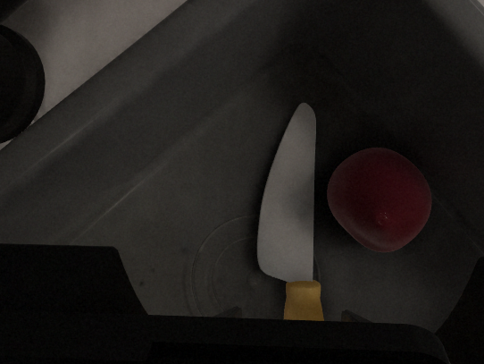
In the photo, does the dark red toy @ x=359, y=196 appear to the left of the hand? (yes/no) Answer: no
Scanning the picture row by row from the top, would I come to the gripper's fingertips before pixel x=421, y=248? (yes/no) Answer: no
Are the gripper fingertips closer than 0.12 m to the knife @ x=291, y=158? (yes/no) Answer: yes
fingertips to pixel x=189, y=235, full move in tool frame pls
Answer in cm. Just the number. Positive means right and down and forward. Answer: [-4.7, -1.5, +2.9]
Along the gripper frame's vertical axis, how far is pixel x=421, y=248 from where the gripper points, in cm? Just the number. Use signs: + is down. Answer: -1.4
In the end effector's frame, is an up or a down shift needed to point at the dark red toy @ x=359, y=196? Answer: up
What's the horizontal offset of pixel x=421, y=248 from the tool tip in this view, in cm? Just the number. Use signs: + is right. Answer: +5.7
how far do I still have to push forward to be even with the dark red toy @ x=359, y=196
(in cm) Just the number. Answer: 0.7
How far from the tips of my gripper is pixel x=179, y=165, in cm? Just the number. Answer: 8.1
